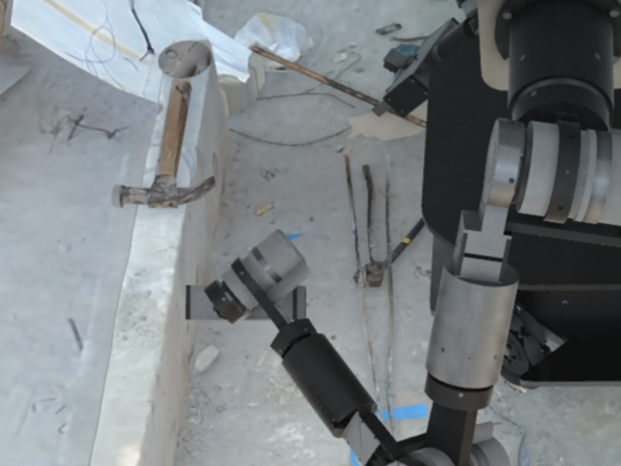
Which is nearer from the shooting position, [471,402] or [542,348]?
[471,402]

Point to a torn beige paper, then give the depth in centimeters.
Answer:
(372, 124), 379.9 centimeters

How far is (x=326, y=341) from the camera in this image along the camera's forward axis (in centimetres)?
290.6

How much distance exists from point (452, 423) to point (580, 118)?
15.01 inches

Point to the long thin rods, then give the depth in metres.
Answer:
[391, 300], 3.528 metres

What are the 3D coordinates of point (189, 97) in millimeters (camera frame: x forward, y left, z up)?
(3579, 176, 195)

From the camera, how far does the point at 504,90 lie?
3.010 metres

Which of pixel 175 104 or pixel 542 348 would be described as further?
pixel 175 104

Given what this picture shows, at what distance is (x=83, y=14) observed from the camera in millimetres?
3889

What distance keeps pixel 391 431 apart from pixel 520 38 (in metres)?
0.747

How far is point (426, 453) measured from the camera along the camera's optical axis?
2.836 metres

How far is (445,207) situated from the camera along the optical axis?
3223 mm

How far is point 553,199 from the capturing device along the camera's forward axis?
2.671m

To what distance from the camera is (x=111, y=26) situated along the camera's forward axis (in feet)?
12.734

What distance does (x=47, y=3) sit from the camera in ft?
12.783

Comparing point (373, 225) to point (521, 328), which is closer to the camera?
point (521, 328)

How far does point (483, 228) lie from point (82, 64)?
1.262 m

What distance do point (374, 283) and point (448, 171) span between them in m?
0.339

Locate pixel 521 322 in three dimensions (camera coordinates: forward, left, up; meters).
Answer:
(3.311, -0.282, -0.120)
